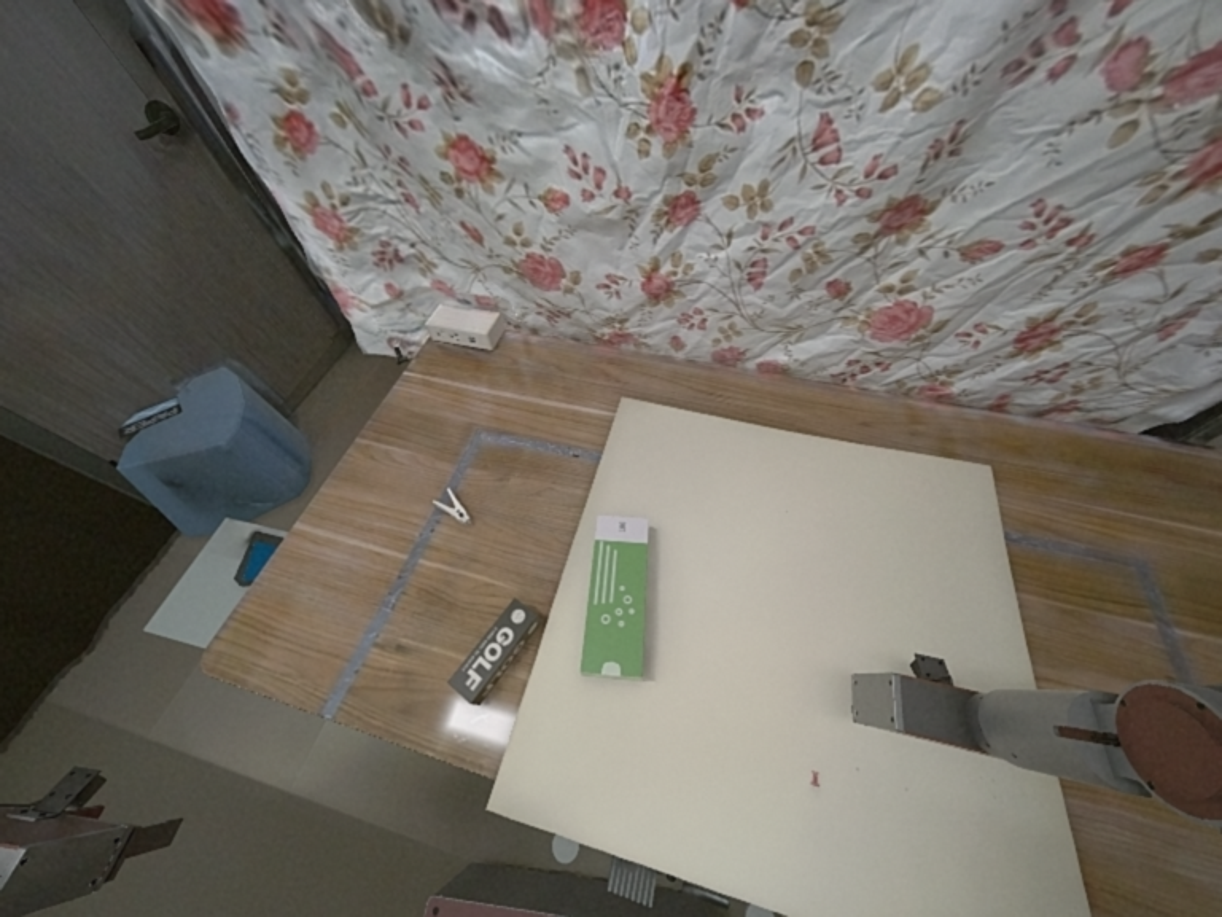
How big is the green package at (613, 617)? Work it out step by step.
True span ~ 20.6 cm
Opposite edges: (611, 678), (618, 515)
Span in pixels = sqrt((618 - 611)**2 + (678 - 515)**2) = 163 px
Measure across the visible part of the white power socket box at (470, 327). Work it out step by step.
True span ~ 15.2 cm
Opposite edges: (428, 320), (502, 333)
Span in pixels = sqrt((502 - 428)**2 + (333 - 320)**2) = 75 px
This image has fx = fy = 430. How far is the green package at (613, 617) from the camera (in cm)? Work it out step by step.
Depth = focal length * true span / span in pixels = 430 * 20.6 / 163 = 54.3 cm
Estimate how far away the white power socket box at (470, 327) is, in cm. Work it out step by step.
Depth = focal length * true span / span in pixels = 430 * 15.2 / 75 = 87.1 cm
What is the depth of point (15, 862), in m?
0.31
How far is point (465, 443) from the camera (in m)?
0.77
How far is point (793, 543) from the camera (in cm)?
63.4
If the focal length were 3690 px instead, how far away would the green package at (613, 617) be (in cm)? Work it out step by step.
Depth = focal length * true span / span in pixels = 3690 * 20.6 / 163 = 466.3 cm
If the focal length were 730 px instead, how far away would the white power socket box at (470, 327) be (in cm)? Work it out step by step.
Depth = focal length * true span / span in pixels = 730 * 15.2 / 75 = 147.9 cm
